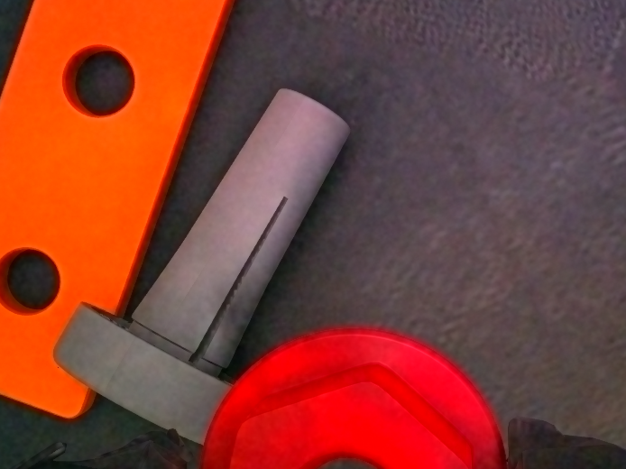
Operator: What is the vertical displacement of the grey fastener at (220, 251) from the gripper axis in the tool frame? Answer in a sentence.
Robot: In the gripper frame, the grey fastener at (220, 251)'s up/down displacement from the approach line is 4 mm up.
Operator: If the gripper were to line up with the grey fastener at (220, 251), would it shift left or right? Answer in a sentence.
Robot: Horizontally, the grey fastener at (220, 251) is offset from the gripper to the left.
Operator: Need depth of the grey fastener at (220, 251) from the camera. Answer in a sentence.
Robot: The grey fastener at (220, 251) has a depth from the camera of 165 mm.
